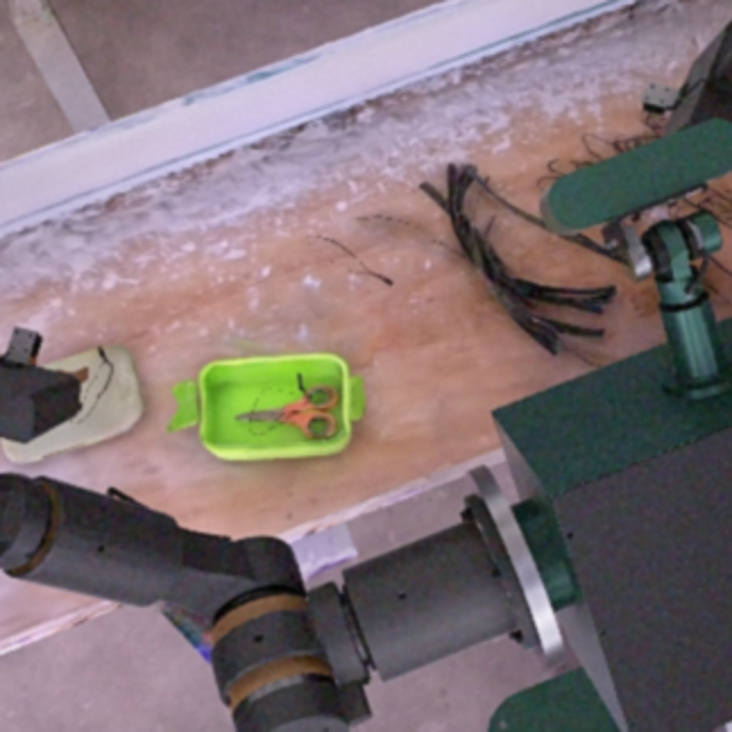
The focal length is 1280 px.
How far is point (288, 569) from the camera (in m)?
1.031
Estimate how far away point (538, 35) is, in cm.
160.4
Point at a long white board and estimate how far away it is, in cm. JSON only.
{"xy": [143, 148], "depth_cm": 160.1}
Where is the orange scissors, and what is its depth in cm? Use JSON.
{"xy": [309, 411], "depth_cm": 142.4}
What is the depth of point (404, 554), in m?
1.001
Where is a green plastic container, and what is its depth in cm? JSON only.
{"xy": [239, 388], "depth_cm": 145.5}
